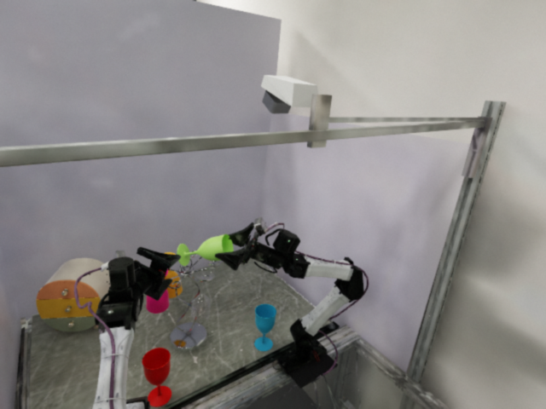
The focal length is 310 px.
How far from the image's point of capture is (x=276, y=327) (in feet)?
4.505

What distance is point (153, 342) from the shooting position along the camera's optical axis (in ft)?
4.118

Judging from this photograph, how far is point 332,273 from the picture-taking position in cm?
108.2

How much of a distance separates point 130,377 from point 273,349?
1.728 feet

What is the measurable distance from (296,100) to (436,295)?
35.95 inches

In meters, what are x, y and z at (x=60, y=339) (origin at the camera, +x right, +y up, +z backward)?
(-0.840, -0.533, -1.238)

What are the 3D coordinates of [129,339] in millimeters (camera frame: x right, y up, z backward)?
(-315, -297, -689)

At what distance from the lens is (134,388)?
1061 millimetres

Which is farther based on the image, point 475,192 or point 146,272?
point 475,192

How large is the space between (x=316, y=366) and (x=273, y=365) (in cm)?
16.4

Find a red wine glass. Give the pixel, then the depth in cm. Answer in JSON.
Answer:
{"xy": [160, 359], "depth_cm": 103.5}

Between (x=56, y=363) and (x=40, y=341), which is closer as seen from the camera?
(x=56, y=363)

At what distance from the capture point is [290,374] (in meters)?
1.145

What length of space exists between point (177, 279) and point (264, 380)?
19.66 inches

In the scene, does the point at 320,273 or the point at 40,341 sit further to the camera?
the point at 40,341

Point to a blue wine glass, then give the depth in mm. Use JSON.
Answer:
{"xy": [264, 325], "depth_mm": 1198}

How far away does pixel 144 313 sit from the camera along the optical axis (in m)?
1.407

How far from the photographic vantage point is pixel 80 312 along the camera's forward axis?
123.4 cm

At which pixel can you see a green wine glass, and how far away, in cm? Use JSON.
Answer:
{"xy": [212, 248], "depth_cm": 99.1}

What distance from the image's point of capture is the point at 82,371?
1.110 m

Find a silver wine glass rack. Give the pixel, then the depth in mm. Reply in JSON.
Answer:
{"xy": [181, 336], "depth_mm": 1266}
